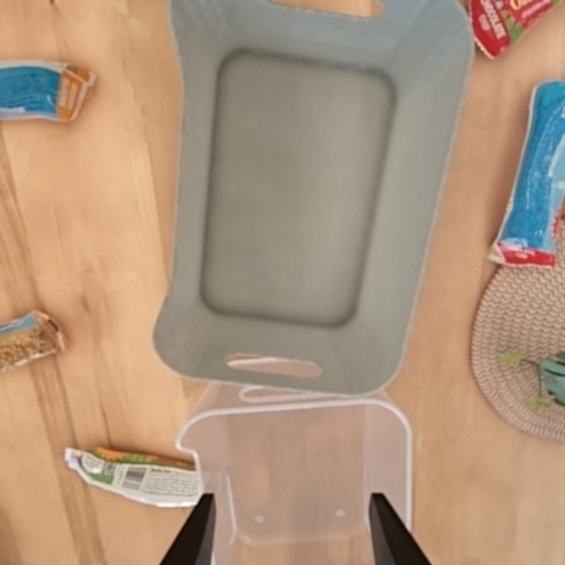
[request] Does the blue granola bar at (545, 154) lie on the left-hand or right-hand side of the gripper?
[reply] right
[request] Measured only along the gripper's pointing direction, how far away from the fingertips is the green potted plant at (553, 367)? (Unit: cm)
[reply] 12.2
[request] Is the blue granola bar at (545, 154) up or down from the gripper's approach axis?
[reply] up
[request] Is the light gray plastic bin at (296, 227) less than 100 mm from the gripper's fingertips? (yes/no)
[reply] no
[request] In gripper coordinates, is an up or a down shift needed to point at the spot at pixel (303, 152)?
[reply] up
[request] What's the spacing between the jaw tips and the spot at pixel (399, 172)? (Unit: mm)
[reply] 189
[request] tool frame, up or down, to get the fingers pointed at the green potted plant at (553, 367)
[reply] down
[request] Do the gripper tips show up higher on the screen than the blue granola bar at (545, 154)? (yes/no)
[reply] no
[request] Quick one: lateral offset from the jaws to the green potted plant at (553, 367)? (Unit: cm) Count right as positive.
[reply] +17.0
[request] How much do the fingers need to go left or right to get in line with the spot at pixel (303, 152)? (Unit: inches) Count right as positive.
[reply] +0.4
